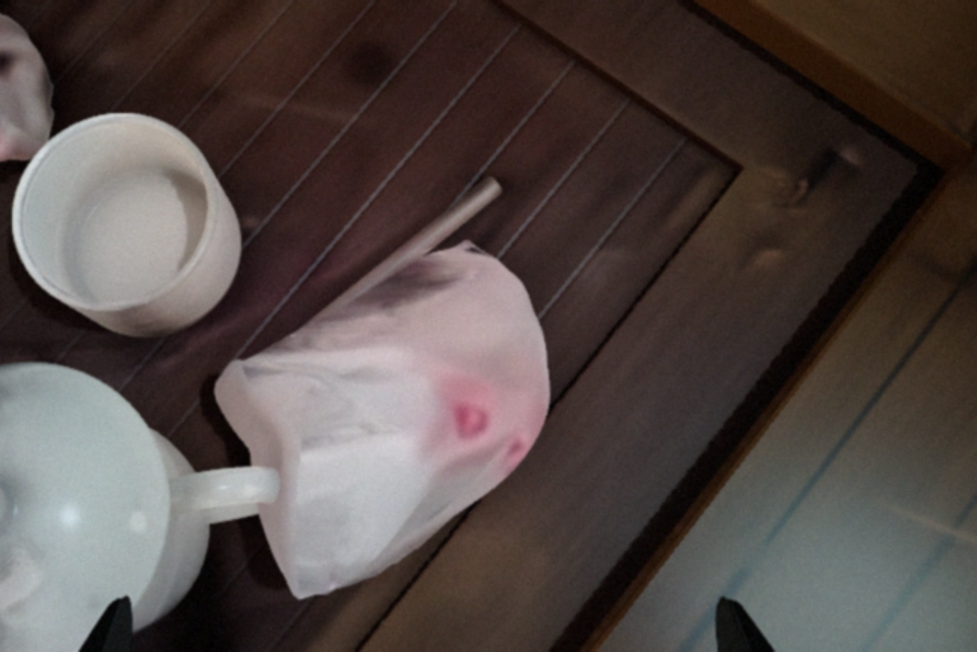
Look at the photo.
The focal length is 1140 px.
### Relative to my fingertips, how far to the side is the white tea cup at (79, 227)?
Left 13.4 cm

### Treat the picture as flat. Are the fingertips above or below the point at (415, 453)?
Below

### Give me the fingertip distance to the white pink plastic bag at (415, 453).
22.6 cm

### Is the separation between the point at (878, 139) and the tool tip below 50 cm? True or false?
True

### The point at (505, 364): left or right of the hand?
Right

